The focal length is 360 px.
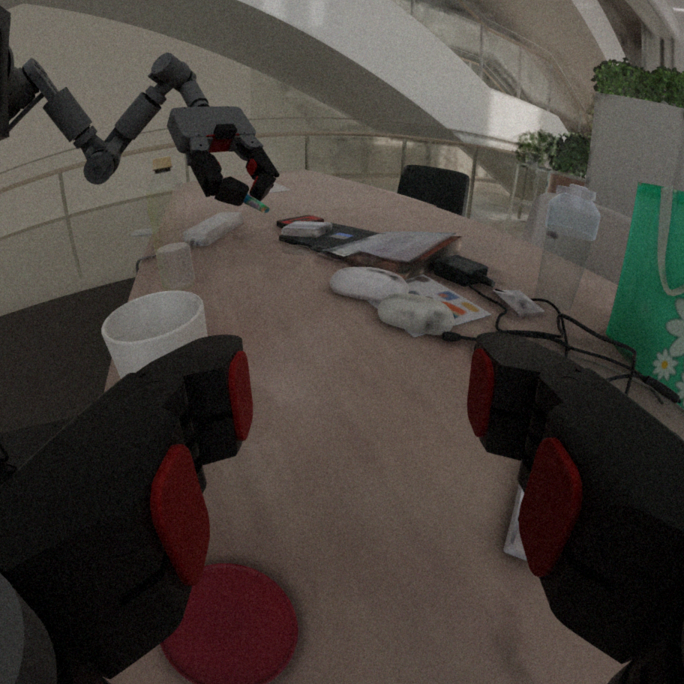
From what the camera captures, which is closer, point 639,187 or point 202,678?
point 202,678

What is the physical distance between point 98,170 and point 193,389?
32.73 inches

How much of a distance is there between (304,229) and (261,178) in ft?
0.544

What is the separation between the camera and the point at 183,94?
0.645 metres

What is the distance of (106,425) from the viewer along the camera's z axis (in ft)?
0.253

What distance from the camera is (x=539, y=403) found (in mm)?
102

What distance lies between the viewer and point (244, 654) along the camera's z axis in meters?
0.142

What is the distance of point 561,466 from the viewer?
0.217ft

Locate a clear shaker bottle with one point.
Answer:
(558, 278)

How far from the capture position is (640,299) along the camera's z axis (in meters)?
0.368

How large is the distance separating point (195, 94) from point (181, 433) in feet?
2.824

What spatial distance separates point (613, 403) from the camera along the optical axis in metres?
0.081

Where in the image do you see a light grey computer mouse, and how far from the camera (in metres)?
[414,310], 0.433 metres

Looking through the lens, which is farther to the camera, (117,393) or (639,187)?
(639,187)

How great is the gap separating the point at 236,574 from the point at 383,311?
0.349 m

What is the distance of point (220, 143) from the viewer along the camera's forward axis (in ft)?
2.100

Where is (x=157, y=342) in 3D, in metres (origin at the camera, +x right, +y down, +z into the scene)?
(-0.128, 0.000, 0.226)

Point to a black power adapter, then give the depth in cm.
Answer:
(466,270), 57.2 cm

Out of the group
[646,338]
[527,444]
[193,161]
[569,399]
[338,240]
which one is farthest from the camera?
[338,240]

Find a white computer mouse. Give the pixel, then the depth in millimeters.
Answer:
[379,280], 508 millimeters

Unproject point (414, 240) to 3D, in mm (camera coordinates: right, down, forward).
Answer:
(143, -203, 681)
